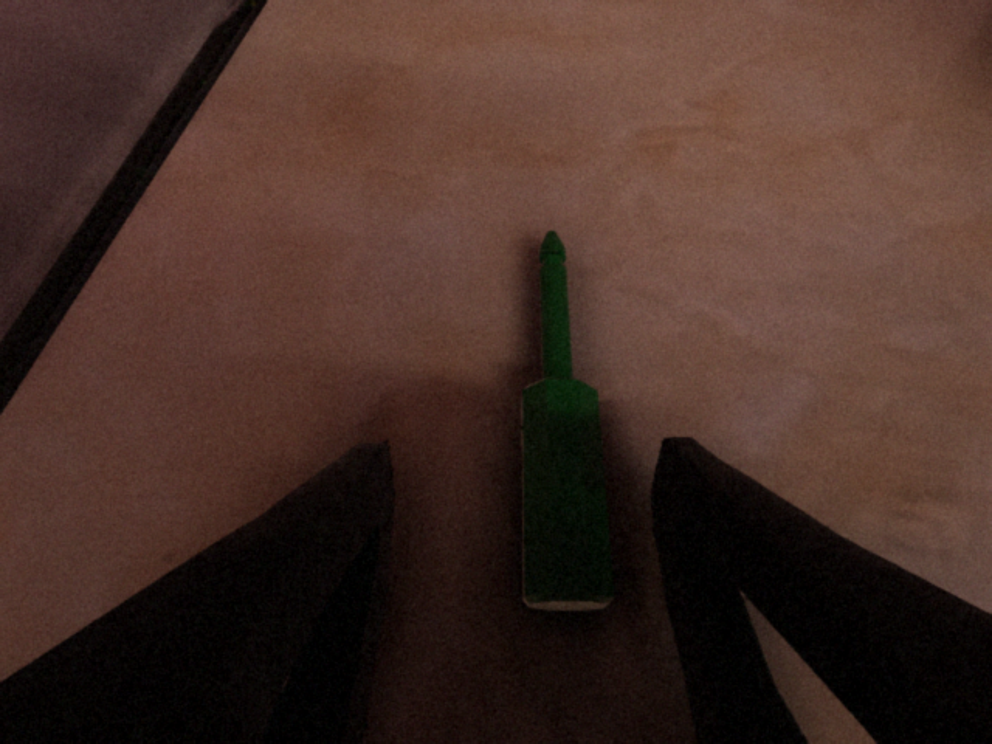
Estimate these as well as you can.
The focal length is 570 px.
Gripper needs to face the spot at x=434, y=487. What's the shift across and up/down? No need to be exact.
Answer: Move 2 centimetres left and 2 centimetres down.
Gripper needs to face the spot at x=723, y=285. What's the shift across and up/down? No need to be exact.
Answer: Move 5 centimetres right and 1 centimetre up.
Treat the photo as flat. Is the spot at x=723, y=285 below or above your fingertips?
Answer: In the photo, the spot at x=723, y=285 is above the fingertips.
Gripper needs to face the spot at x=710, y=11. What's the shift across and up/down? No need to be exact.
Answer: Move 6 centimetres right and 6 centimetres up.
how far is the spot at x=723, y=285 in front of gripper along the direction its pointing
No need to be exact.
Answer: Estimated 5 centimetres.
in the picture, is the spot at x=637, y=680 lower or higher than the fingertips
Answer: The spot at x=637, y=680 is lower in the picture.
